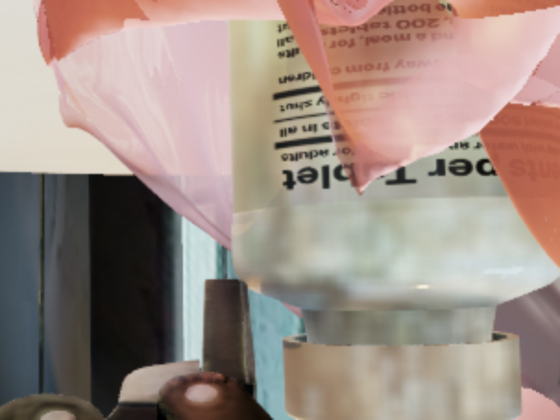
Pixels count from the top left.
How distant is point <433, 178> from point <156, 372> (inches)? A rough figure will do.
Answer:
2 in
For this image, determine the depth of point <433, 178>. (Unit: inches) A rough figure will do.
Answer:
6 in
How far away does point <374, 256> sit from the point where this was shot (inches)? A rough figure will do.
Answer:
5 in
